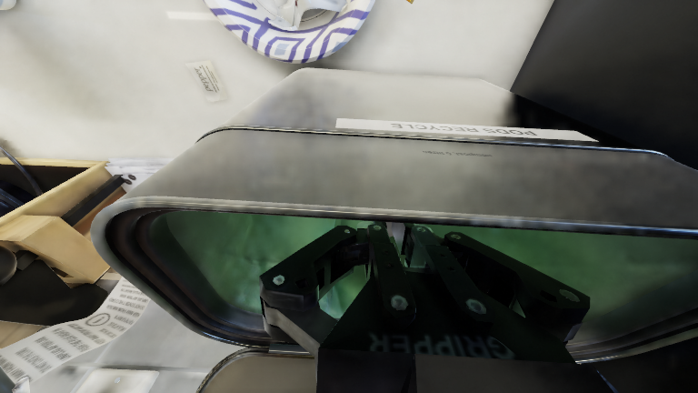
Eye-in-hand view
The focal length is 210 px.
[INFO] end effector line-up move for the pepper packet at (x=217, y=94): 7.1 inches to the left, 4.0 inches up
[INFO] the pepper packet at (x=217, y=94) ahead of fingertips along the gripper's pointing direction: 4.1 inches
